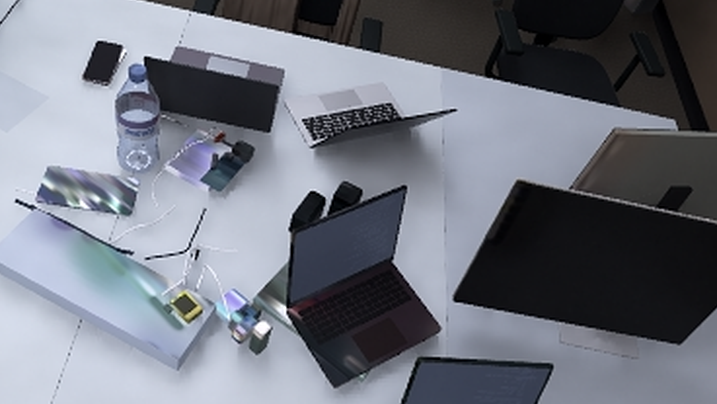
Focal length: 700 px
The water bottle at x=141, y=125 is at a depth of 156 centimeters.
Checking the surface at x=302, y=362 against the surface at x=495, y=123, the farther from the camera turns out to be the surface at x=495, y=123.
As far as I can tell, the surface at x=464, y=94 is 218 centimeters from the camera.
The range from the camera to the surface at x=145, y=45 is 198 centimeters.
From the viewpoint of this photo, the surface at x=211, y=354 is 145 centimeters away.
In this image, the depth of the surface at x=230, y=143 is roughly 183 centimeters.
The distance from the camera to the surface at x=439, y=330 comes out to 158 centimeters.
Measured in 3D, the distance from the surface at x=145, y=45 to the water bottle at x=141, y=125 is 52 centimeters.
